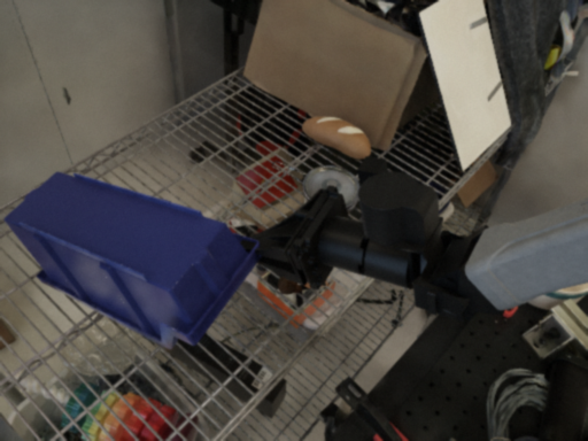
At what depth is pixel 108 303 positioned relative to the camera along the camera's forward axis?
2.233ft

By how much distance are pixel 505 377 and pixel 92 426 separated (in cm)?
77.0

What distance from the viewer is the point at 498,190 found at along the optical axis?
63.82 inches

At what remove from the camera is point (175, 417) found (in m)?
1.057

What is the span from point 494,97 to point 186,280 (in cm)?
77.2

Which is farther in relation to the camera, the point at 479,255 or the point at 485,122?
the point at 485,122

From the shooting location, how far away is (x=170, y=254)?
55.8 centimetres

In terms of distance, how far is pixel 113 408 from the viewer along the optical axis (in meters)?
1.011

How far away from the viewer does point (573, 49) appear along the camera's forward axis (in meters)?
1.239

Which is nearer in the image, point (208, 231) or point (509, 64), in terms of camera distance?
point (208, 231)

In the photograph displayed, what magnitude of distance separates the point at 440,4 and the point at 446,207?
2.166ft

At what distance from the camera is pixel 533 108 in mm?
1107

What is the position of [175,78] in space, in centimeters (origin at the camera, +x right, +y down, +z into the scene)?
(-42.6, -50.8, 186.9)

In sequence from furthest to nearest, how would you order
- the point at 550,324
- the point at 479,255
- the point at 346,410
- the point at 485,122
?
the point at 485,122, the point at 550,324, the point at 346,410, the point at 479,255

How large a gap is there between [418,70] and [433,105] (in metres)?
0.813

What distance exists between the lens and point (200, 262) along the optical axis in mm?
540

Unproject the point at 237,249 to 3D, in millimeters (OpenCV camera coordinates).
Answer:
(-64, 33, 591)

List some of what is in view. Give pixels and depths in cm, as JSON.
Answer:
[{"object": "blue storage box", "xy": [152, 242], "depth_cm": 57.9}, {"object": "white flat board", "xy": [466, 101], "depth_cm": 97.2}, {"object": "toy bread loaf", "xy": [337, 132], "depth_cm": 96.4}]
